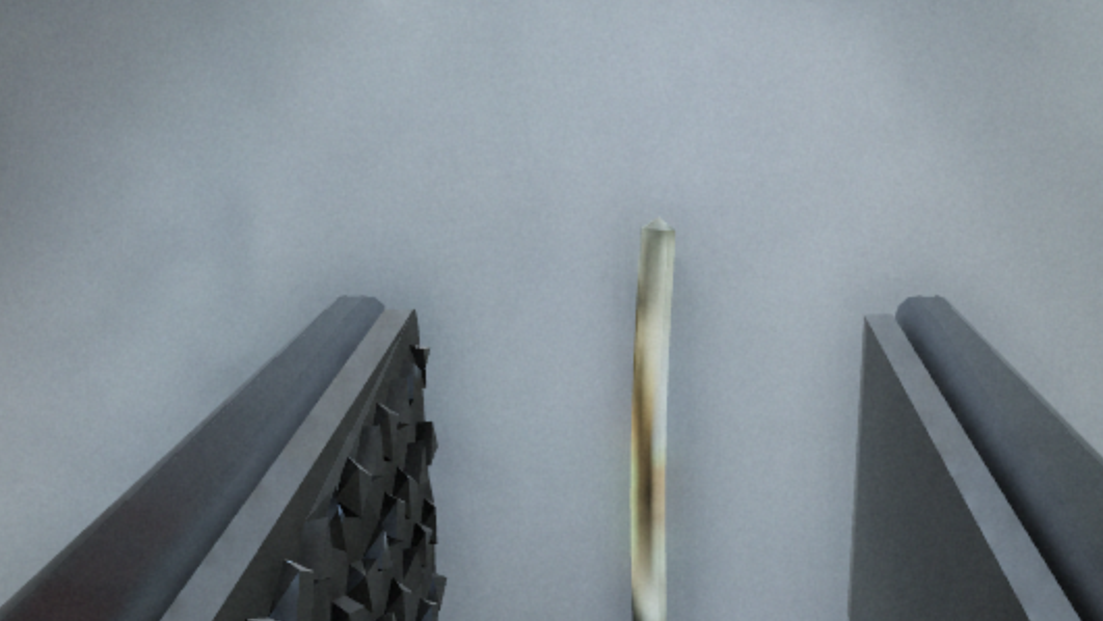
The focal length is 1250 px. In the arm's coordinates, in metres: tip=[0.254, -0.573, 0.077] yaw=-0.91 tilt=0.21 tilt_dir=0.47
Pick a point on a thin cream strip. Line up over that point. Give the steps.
Thin cream strip: at (661, 239)
Where the gripper would land: (635, 408)
Error right in the image ≈ 0.003 m
Error up in the image ≈ 0.017 m
Image right, in the arm's axes = (cos(yaw), sin(yaw)) = (cos(-0.91), sin(-0.91)) = (0.614, -0.790)
Image up, in the arm's axes = (-sin(yaw), cos(yaw)) = (0.790, 0.614)
Move = error right · image right + error up · image up = 0.003 · (0.614, -0.790) + 0.017 · (0.790, 0.614) = (0.015, 0.008) m
Goal = tip + move = (0.254, -0.573) + (0.015, 0.008) = (0.269, -0.565) m
Length of the move = √(0.015² + 0.008²) = 0.017 m
Lined up to begin with (within 0.02 m)? 0.017 < 0.02, so yes
